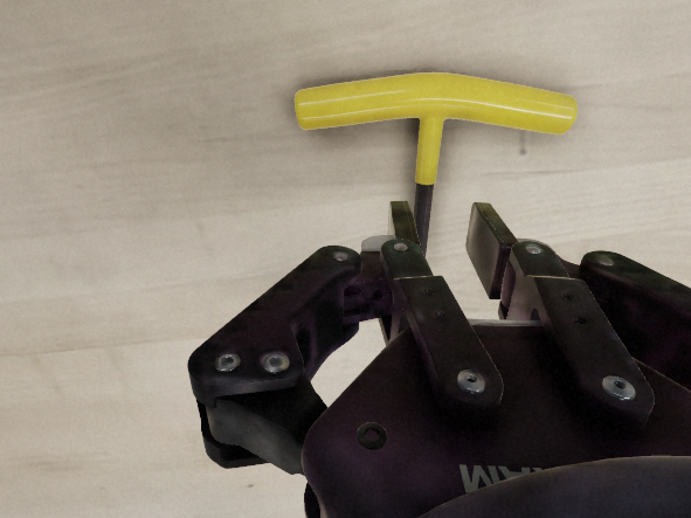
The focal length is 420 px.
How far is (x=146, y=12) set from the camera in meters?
0.183

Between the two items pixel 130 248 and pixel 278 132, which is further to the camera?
pixel 130 248

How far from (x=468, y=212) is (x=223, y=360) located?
0.582 ft

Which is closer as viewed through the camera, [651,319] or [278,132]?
[651,319]

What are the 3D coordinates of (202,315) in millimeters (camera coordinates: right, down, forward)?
(-91, 35, 269)

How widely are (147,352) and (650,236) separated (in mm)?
318

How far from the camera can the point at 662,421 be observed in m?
0.077

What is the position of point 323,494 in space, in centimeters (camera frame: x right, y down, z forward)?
(-0.4, 3.6, 6.7)

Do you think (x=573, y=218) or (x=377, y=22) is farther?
(x=573, y=218)

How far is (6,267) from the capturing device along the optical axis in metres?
0.254

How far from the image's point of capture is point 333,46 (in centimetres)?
18.9

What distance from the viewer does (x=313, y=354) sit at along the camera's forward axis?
0.113 meters

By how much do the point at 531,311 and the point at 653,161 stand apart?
6.63 inches

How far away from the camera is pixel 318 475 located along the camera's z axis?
69 millimetres

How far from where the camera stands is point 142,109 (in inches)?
8.06

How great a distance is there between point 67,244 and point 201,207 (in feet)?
0.285

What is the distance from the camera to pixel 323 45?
7.42 inches
